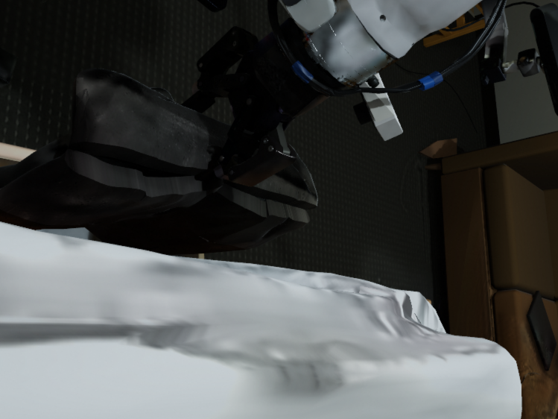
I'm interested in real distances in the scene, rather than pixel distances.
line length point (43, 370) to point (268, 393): 12.2 centimetres
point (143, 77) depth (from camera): 188.2 centimetres
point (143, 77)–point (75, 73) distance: 21.7 centimetres
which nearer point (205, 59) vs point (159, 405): point (159, 405)
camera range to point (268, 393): 33.8 centimetres
